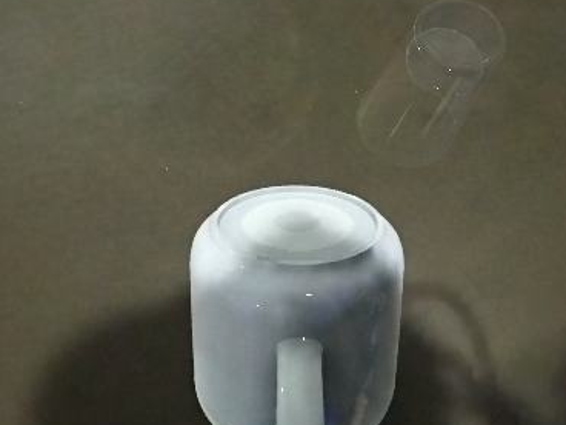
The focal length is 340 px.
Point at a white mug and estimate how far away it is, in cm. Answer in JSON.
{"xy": [328, 368], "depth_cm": 10.3}
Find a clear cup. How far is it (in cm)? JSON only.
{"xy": [445, 46], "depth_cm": 17.7}
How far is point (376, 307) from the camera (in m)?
0.102
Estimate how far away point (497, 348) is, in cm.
21.8
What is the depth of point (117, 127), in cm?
25.1
